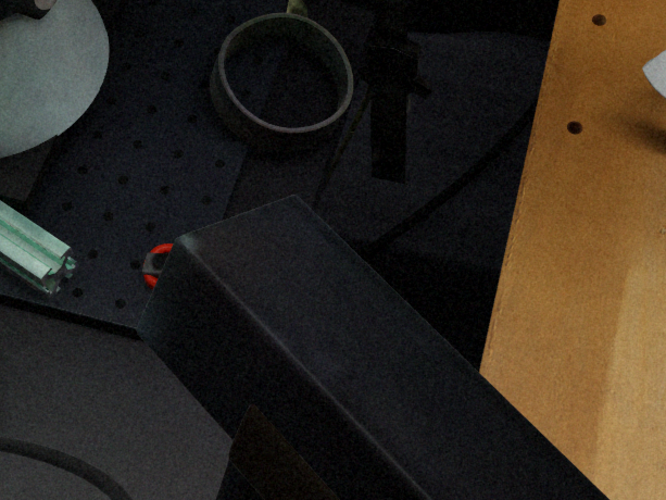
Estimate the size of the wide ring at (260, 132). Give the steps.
Real span ≈ 8.4 cm
Edge pixels: (234, 28), (327, 136)
Span in the image = √((327 − 234)² + (136 − 28)²) = 143 px
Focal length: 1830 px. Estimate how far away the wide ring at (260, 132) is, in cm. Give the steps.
Distance = focal length × real span / span in the image = 1830 × 8.4 / 143 = 107.5 cm
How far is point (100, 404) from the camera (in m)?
0.988
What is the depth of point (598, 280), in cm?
99.8
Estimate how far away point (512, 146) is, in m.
2.069
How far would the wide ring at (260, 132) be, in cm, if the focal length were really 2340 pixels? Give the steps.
Distance = focal length × real span / span in the image = 2340 × 8.4 / 143 = 137.5 cm
